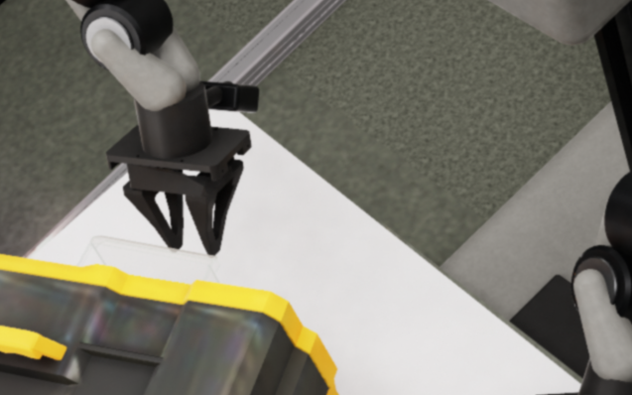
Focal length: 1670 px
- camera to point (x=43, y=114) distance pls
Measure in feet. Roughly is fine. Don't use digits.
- Nine feet.
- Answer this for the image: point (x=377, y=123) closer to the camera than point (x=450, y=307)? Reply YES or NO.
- NO.
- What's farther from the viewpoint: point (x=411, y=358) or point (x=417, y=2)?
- Point (x=417, y=2).
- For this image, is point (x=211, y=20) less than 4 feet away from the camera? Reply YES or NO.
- NO.
